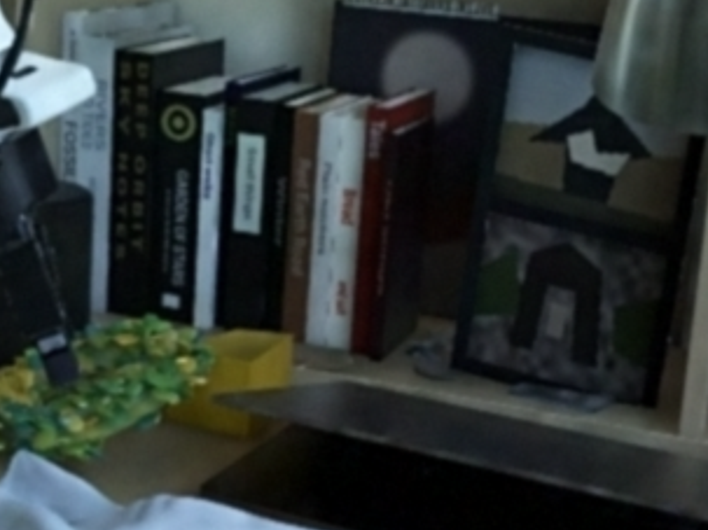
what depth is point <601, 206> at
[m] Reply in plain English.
From the viewpoint of this photo, point <601, 206> is 1.19 m away.

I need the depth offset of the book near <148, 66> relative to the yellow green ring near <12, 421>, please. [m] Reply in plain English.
The depth gap between the yellow green ring near <12, 421> and the farther book near <148, 66> is 0.25 m.

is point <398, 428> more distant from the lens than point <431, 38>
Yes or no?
no

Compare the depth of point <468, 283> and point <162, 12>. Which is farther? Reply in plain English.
Seen from the camera, of point <468, 283> and point <162, 12> the further one is point <162, 12>.

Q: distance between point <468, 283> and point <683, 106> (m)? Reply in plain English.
The Euclidean distance from point <468, 283> to point <683, 106> measures 0.63 m.

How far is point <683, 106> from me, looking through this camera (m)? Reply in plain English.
Point <683, 106> sits 0.61 m from the camera.

